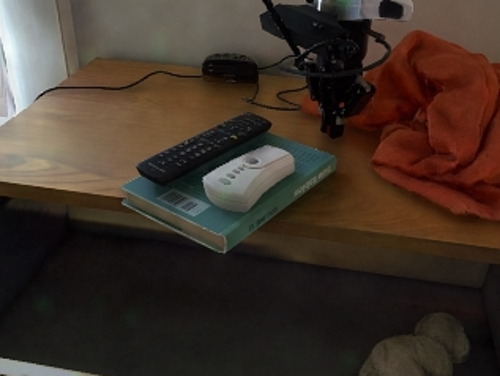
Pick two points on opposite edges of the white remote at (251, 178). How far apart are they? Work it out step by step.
Real size: about 5.5 cm
Endpoints: (238, 156), (261, 195)
Size in the image = sqrt((261 - 238)^2 + (195 - 156)^2) = 45 px
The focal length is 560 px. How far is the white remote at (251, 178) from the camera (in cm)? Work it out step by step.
Depth = focal length * real size / size in the image = 560 * 5.5 / 45 = 68.4 cm
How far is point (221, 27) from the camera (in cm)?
105.9
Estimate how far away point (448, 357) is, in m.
0.721
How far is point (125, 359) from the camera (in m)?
0.758
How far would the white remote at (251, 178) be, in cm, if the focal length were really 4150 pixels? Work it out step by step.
Depth = focal length * real size / size in the image = 4150 * 5.5 / 45 = 507.2 cm
